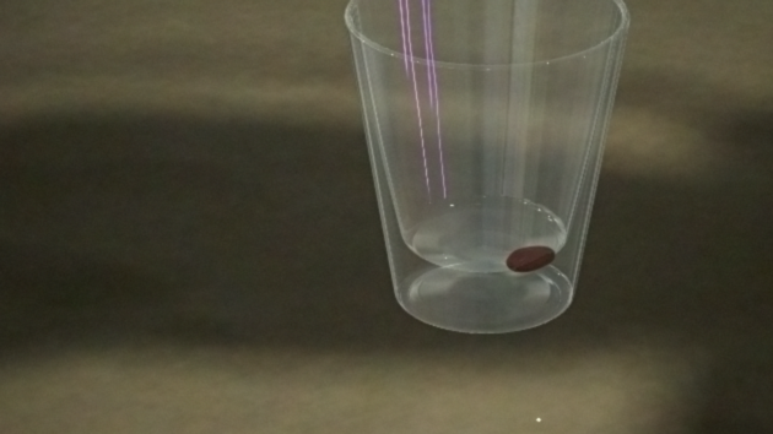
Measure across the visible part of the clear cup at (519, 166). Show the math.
Real size ≈ 6.1 cm
Endpoints: (372, 166), (600, 166)
Size in pixels = 600 - 372 = 228 px
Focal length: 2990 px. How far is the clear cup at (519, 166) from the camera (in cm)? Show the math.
Distance from the camera = focal length * real size / size in pixels = 2990 * 6.1 / 228 = 80.0 cm
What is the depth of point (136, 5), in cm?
102.6
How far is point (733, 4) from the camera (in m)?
1.03
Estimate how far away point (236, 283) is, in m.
0.84
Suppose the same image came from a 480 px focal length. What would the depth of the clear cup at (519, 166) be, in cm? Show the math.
Distance from the camera = focal length * real size / size in pixels = 480 * 6.1 / 228 = 12.8 cm
